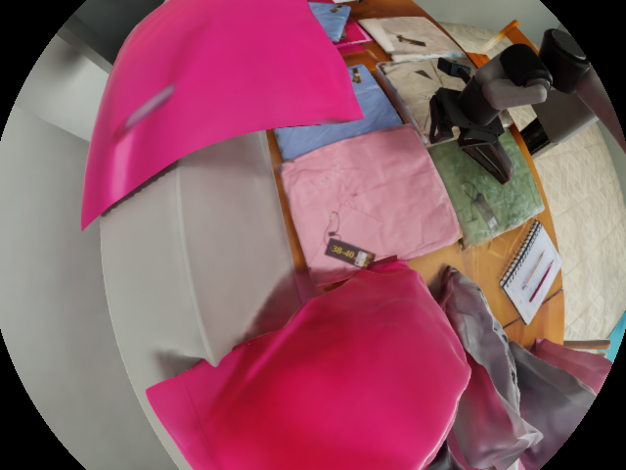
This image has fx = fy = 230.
Prompt: Need the closer of the filled bright pink bag at (343, 408) and the pink wrapped shirt at (352, 186) to the camera. Answer in JSON.
Response: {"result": "filled bright pink bag"}

Prompt: What is the distance between the camera and the white spiral notebook at (517, 270)? I need it in centimeters. Roughly is fine. Answer in JSON.
Response: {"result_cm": 36}

Prompt: how far away is the spot at (221, 374) from the camera in this shot
I need it in centimeters. Roughly is fine. Answer in JSON.
Response: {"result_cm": 13}

Prompt: Say whether the large pink bag at (254, 46) is located less than 9 centimetres from the camera that shot this. Answer in JSON.
Response: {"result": false}

Prompt: The spot at (218, 437) or the spot at (353, 117): which one is nearer the camera? Answer in JSON.
Response: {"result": "spot at (218, 437)"}

Prompt: Which is at a greater distance from the camera, the spot at (411, 291) or the spot at (444, 231)? Answer in JSON.
Response: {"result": "spot at (444, 231)"}

Prompt: What is the direct line distance between the spot at (353, 117) and the filled bright pink bag at (343, 408)? I need it in centimeters. Roughly is fine. Answer in JSON.
Response: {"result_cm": 20}

Prompt: Give the depth of the spot at (143, 167) relative to the camera. I need it in centimeters. Roughly is fine. Answer in JSON.
Response: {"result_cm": 14}

